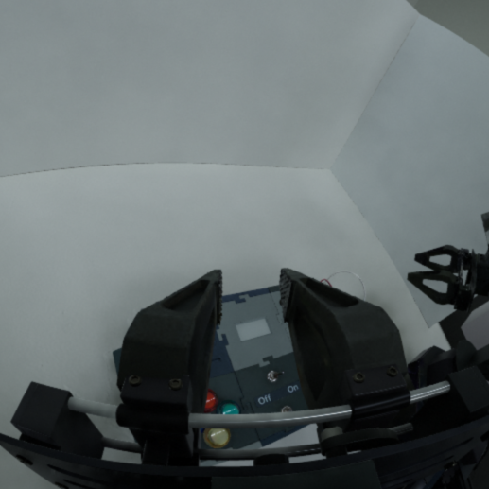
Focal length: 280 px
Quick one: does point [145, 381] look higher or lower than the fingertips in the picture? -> lower
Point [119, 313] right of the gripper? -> no
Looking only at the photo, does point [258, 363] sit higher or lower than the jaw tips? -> lower
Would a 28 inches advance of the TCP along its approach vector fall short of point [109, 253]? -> no
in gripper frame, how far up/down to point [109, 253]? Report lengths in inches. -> down by 5.6
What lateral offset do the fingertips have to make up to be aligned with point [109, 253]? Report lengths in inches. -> left by 9.1
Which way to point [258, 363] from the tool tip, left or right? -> right
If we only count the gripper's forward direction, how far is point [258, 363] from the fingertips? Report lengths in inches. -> 5.0
